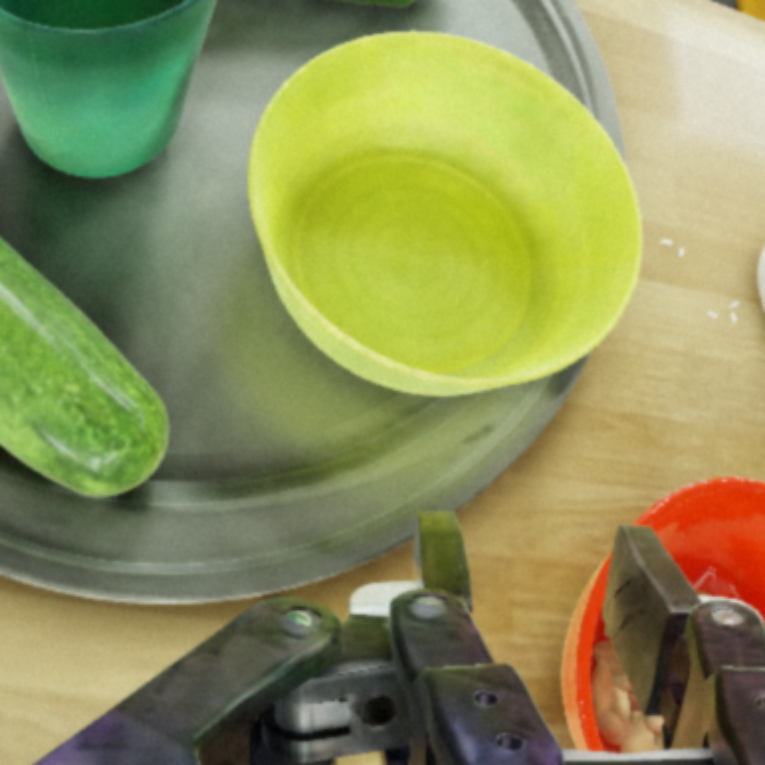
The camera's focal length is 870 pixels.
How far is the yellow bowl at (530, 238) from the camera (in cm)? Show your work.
Actual size ≈ 11.9 cm
Edges: (386, 33), (504, 386)
Apparent size = √((504 - 386)² + (386 - 33)²) = 372 px
Depth = focal length × actual size / apparent size = 870 × 11.9 / 372 = 27.8 cm
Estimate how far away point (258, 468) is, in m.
0.254
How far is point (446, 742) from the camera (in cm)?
8.7
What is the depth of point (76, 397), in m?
0.205
